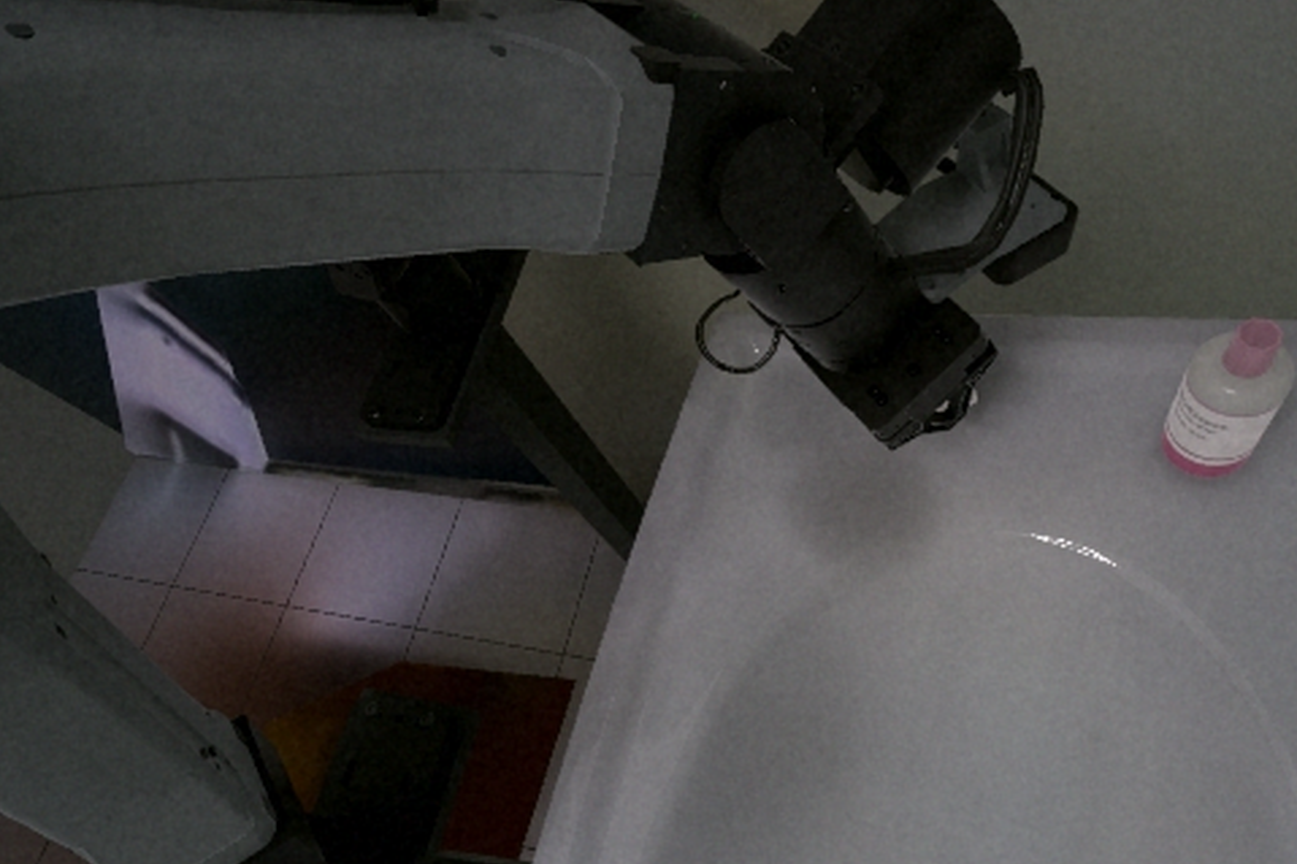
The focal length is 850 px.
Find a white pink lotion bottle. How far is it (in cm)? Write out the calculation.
Pixel: (1222, 372)
Edges: (1186, 370), (1269, 421)
Apparent size = sqrt((1269 - 1186)^2 + (421 - 370)^2) = 97 px
Real size ≈ 4.4 cm
Depth = focal length * real size / apparent size = 850 * 4.4 / 97 = 38.6 cm
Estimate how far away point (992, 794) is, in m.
0.520
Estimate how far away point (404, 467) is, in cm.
161.4
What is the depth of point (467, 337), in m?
0.621
